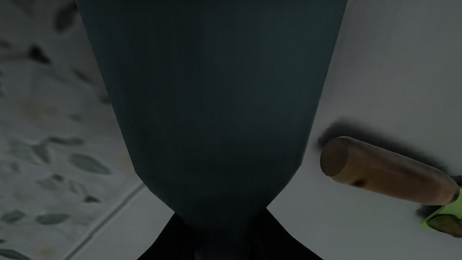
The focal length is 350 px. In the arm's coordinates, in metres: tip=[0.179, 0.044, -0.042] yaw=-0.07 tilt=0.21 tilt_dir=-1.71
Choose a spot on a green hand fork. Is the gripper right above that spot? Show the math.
Green hand fork: at (367, 173)
Going straight down, the gripper lands at: (216, 108)
Offset right in the image ≈ 0.067 m
Offset up in the image ≈ -0.019 m
Image right, in the arm's axes = (cos(yaw), sin(yaw)) = (cos(-0.07), sin(-0.07)) = (0.998, -0.070)
Image up, in the arm's axes = (-sin(yaw), cos(yaw)) = (0.070, 0.998)
Move = offset right · image right + offset up · image up = 0.067 · (0.998, -0.070) + (-0.019) · (0.070, 0.998) = (0.066, -0.024) m
Goal = tip + move = (0.179, 0.044) + (0.066, -0.024) = (0.245, 0.020) m
Distance to move = √(0.066² + (-0.024)²) = 0.070 m
Lined up (within 0.02 m)? 0.070 ≥ 0.02, so no
